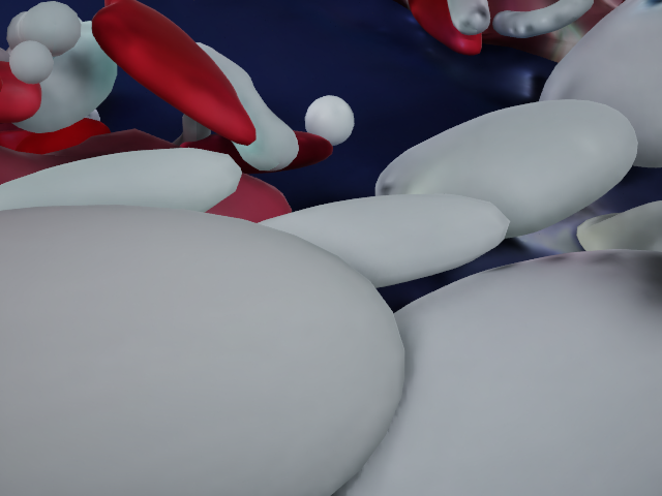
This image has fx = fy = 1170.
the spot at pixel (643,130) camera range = 36.7 centimeters
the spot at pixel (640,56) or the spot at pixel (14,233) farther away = the spot at pixel (640,56)
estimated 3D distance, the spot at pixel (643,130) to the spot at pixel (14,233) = 21.3 centimeters
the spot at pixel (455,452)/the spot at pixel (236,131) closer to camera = the spot at pixel (455,452)
